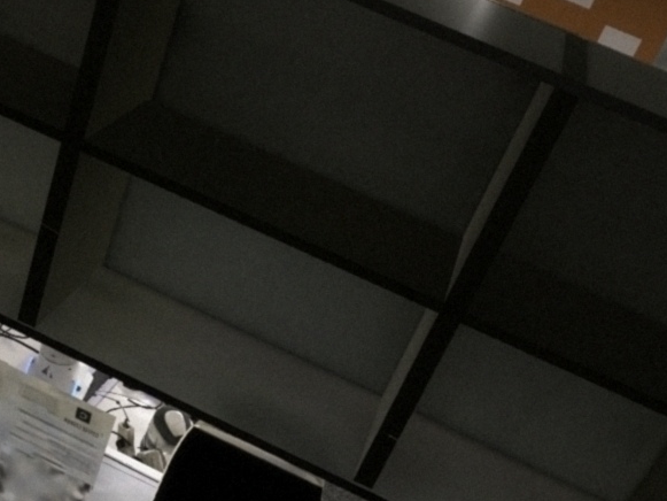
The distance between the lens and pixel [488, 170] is 1.59 m.
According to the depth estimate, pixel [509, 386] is 1.72 m from the camera.
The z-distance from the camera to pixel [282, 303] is 1.76 m.
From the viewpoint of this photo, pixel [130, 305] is 1.73 m away.
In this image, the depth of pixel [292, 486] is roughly 1.57 m.
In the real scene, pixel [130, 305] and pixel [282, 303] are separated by 0.27 m, point to point.
